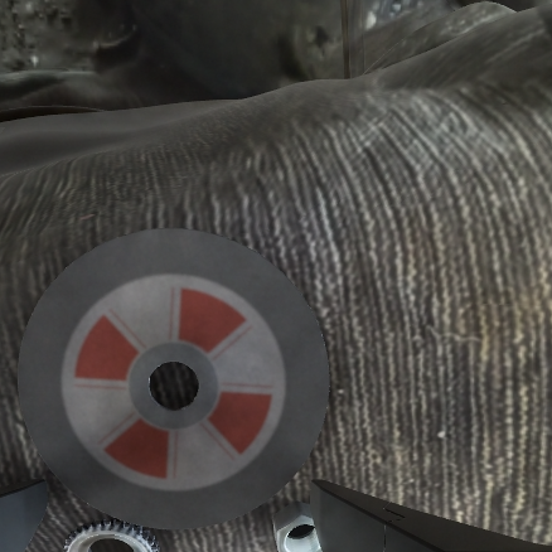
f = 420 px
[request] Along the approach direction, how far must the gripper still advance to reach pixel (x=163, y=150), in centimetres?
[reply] 6.1cm.
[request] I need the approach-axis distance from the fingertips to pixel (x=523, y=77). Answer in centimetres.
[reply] 3.3cm.
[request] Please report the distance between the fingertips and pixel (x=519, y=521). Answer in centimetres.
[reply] 12.0cm.
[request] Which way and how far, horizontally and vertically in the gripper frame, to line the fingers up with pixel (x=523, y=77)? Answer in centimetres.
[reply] 12.6cm to the right, 14.3cm up.
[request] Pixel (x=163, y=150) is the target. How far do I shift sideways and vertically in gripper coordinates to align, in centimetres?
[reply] 1.2cm to the left, 12.4cm up.
